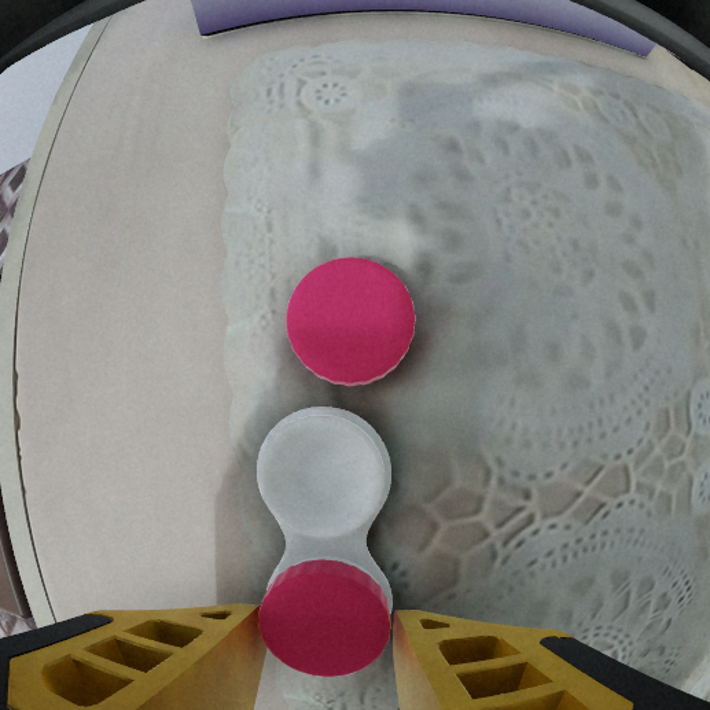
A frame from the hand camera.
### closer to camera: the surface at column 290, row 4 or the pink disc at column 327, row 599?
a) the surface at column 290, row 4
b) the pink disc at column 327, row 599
b

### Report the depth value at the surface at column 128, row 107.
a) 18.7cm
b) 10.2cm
b

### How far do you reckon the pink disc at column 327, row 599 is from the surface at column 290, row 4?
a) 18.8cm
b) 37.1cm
a

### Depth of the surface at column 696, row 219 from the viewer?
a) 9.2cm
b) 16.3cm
a

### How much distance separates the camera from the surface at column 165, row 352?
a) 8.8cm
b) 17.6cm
a

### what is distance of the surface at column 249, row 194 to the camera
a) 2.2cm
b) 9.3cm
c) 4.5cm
b

